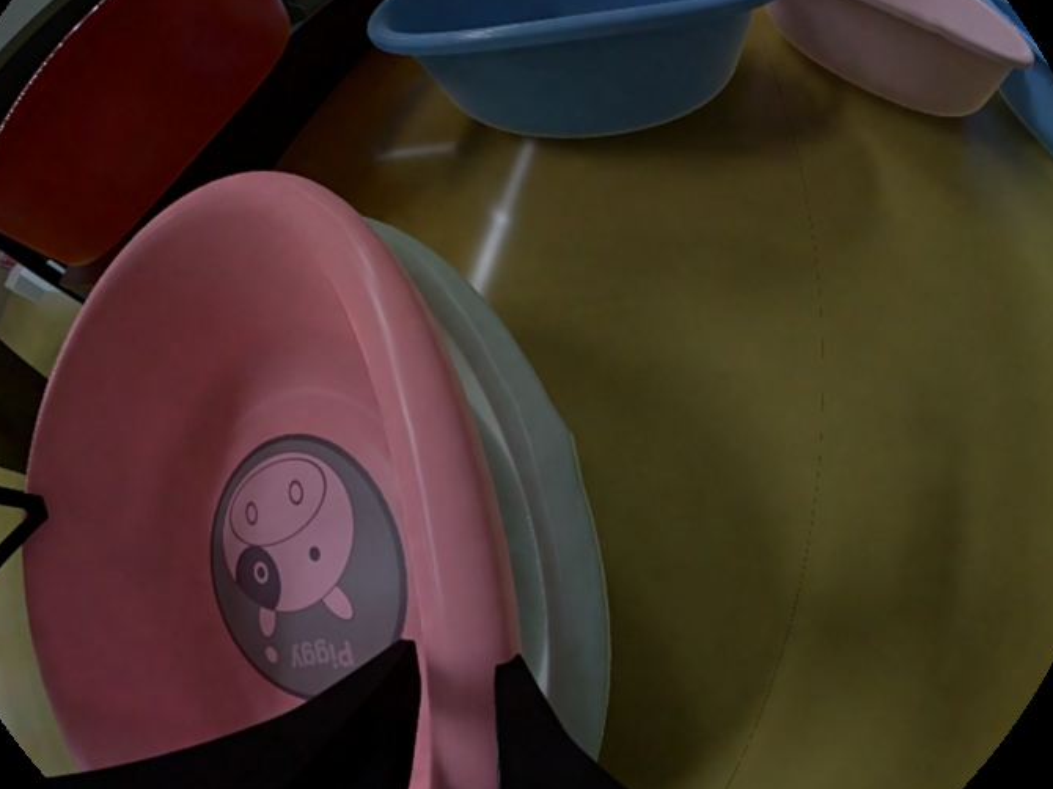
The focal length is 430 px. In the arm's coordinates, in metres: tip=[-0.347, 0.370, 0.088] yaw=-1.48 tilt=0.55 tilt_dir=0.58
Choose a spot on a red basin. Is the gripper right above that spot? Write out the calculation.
Red basin: at (129, 69)
Spot straight below the gripper: (547, 602)
Offset right in the picture ≈ -0.260 m
Offset up in the picture ≈ 0.295 m
Picture right, in the arm's axes = (cos(yaw), sin(yaw)) = (cos(-1.48), sin(-1.48)) = (0.091, -0.996)
Picture up, in the arm's axes = (-sin(yaw), cos(yaw)) = (0.996, 0.091)
Move = offset right · picture right + offset up · picture up = -0.260 · (0.091, -0.996) + 0.295 · (0.996, 0.091) = (0.270, 0.286) m
Goal = tip + move = (-0.347, 0.370) + (0.270, 0.286) = (-0.077, 0.656) m
Length of the move = √(0.270² + 0.286²) = 0.393 m
Lined up (within 0.02 m)? 0.393 ≥ 0.02, so no
